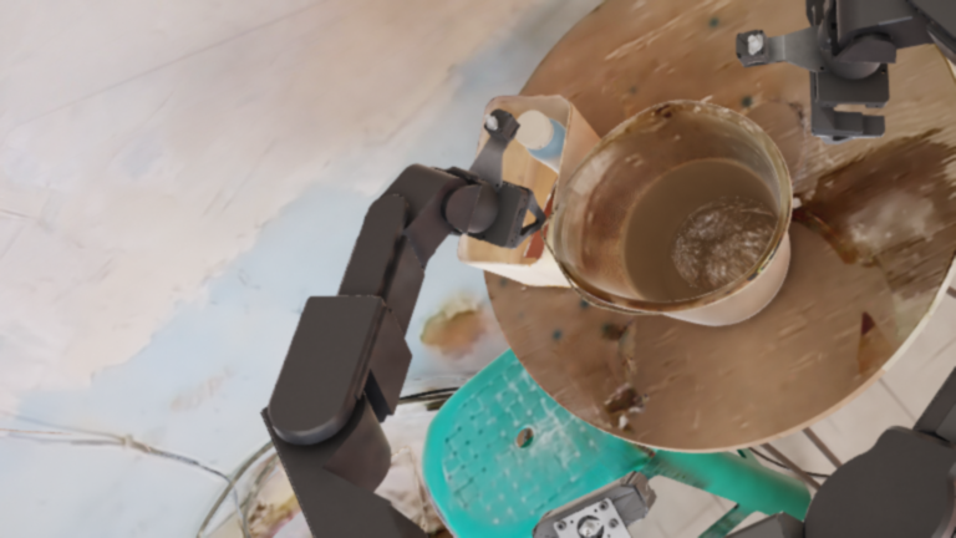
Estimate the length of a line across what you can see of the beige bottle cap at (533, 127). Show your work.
True size ~ 4.2 cm
Edges: (533, 111), (533, 148)
Size in pixels = 148 - 111 = 37 px
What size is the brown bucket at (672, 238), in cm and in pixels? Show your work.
True size ~ 23.6 cm
Edges: (655, 315), (684, 100)
Size in pixels = sqrt((684 - 655)**2 + (315 - 100)**2) = 217 px
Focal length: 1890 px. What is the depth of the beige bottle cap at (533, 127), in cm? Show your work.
Depth = focal length * true size / size in pixels = 1890 * 4.2 / 37 = 214.5 cm
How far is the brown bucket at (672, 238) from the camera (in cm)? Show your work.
Depth = focal length * true size / size in pixels = 1890 * 23.6 / 217 = 205.5 cm
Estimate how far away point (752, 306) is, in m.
2.04
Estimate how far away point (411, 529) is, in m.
1.64
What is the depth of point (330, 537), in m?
1.65
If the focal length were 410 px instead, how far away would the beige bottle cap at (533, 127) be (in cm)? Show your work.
Depth = focal length * true size / size in pixels = 410 * 4.2 / 37 = 46.5 cm
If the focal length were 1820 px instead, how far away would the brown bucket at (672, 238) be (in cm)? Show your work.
Depth = focal length * true size / size in pixels = 1820 * 23.6 / 217 = 197.9 cm
